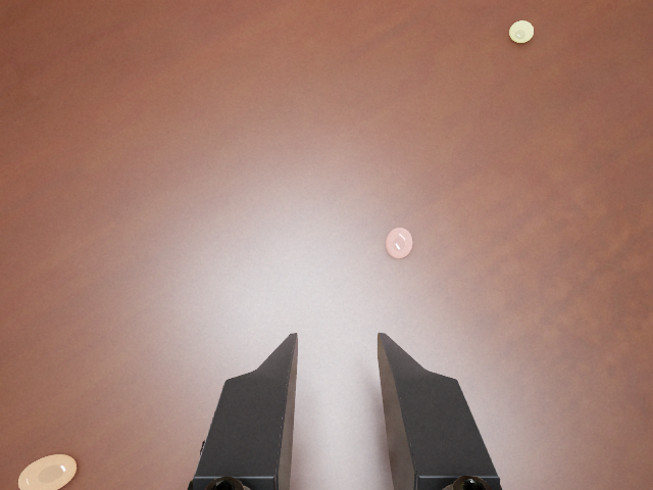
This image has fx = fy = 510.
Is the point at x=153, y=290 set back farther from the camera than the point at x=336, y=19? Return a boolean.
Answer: False
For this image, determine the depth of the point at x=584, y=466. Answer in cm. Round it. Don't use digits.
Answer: Seventeen centimetres.
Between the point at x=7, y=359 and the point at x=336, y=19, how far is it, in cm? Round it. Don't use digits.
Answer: Nineteen centimetres.
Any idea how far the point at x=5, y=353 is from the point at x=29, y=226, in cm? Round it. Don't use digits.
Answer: Five centimetres.
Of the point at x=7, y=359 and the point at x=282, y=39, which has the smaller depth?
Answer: The point at x=7, y=359.
